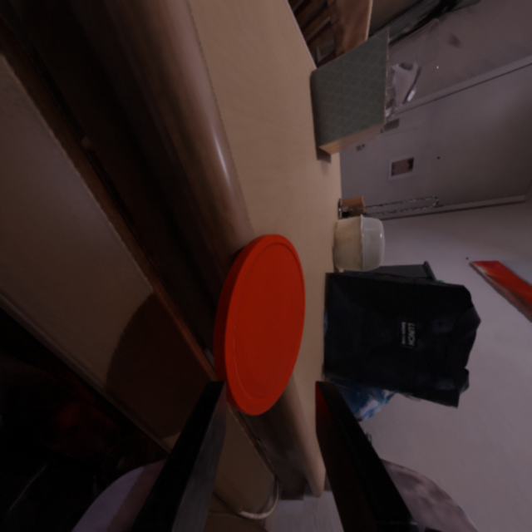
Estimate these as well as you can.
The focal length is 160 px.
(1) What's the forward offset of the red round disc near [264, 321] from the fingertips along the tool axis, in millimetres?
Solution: 69 mm
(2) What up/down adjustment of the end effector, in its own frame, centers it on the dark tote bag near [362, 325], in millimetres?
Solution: down 76 mm
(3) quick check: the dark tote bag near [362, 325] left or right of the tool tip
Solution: right
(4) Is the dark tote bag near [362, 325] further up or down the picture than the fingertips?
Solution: up
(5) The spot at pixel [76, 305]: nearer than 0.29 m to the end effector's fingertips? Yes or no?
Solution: yes
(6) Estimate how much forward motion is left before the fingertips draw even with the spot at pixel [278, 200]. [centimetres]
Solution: 11.2 cm
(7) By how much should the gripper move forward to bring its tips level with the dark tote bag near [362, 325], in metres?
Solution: 0.302 m
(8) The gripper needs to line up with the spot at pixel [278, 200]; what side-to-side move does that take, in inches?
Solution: right 0.5 in
